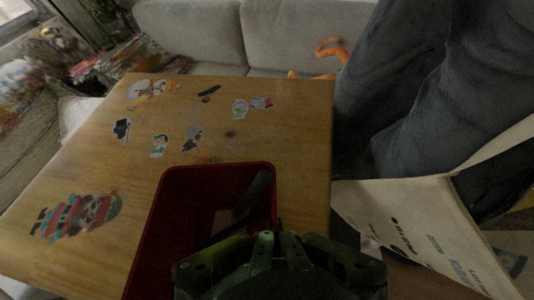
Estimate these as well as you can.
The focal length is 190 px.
the white bag seen at (390, 211) lateral displacement from the jaws ... 18.7cm to the right
the dark grey marker relative to gripper ... 3.9cm to the left, 1.1cm up, 3.7cm forward
